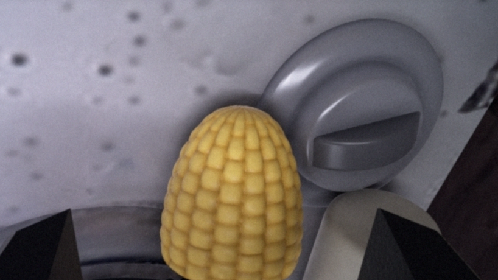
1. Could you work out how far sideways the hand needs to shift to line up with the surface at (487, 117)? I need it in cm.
Right: 8 centimetres.
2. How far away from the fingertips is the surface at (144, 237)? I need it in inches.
2 inches.
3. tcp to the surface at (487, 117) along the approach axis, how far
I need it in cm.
8 centimetres.
